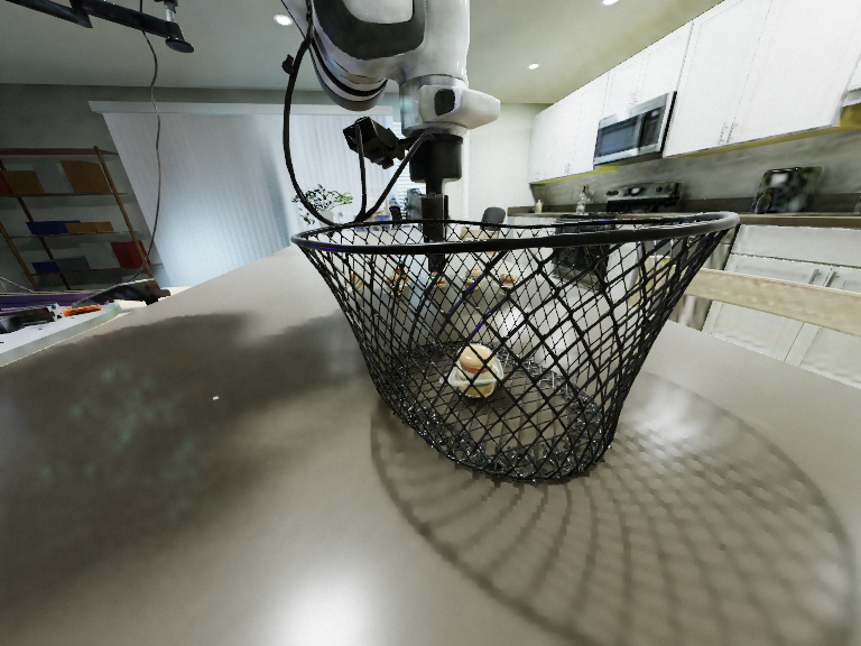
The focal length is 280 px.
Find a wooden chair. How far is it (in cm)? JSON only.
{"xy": [716, 287], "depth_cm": 42.6}
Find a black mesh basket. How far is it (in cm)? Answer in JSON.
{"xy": [714, 228], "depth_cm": 7.1}
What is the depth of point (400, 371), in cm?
21.7
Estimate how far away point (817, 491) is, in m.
0.12
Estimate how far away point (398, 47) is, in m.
0.29
